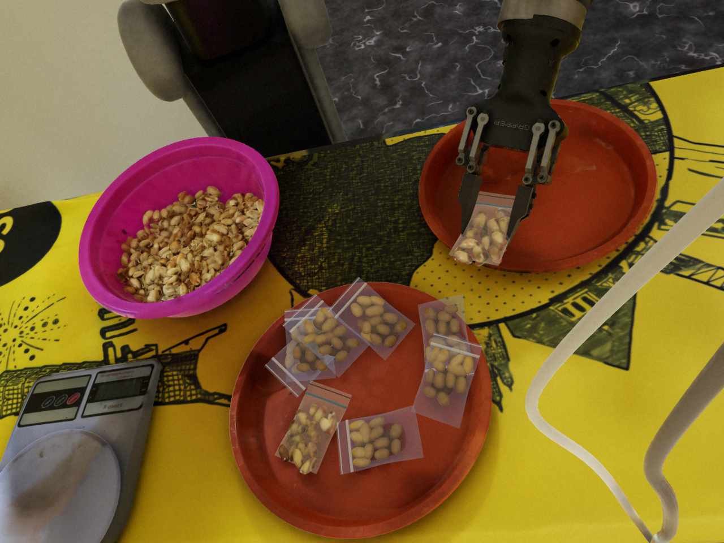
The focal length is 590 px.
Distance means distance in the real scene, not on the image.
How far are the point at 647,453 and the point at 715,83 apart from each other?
24.32 inches

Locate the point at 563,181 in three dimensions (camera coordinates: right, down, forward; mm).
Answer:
(228, -102, 666)

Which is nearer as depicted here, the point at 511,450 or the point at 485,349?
the point at 511,450

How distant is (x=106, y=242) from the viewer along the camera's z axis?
2.345 ft

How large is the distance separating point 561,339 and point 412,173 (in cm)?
28.3

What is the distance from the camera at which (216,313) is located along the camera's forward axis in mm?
684

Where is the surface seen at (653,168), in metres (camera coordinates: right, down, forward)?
(0.304, -0.107, 0.613)

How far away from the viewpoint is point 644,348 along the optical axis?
1.774 feet

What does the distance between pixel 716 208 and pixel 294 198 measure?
666 millimetres

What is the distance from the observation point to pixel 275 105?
2.960 ft

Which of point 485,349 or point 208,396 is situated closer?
point 485,349

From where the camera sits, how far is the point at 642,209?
58.9cm

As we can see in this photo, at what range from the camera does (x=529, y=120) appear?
0.528 metres

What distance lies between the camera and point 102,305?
0.641 meters

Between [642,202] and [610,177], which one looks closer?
[642,202]

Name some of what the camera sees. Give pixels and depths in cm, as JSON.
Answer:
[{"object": "magenta bowl", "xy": [246, 172], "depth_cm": 71.9}, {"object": "cable", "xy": [661, 250], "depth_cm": 13.5}, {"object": "filled bag", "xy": [434, 392], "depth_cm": 54.4}]

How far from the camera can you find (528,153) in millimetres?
544

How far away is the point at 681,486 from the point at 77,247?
0.757 meters
